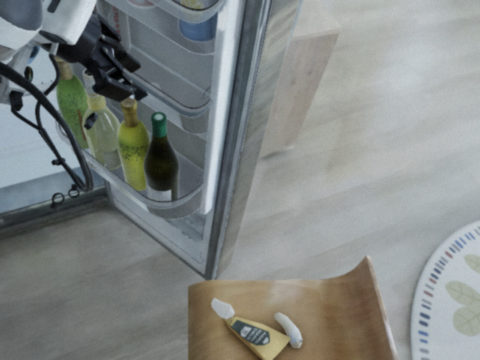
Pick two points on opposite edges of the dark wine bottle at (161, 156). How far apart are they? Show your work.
Actual size ≈ 6.5 cm
Opposite edges: (144, 156), (177, 156)
Size in the image = 177 − 144 = 33 px
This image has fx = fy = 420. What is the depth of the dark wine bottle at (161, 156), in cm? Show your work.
Depth = focal length × actual size ÷ size in the image = 420 × 6.5 ÷ 33 = 82.7 cm
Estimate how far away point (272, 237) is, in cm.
168.6
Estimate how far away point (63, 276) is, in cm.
148.2
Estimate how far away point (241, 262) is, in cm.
160.6
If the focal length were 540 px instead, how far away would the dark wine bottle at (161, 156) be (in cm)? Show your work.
Depth = focal length × actual size ÷ size in the image = 540 × 6.5 ÷ 33 = 106.4 cm
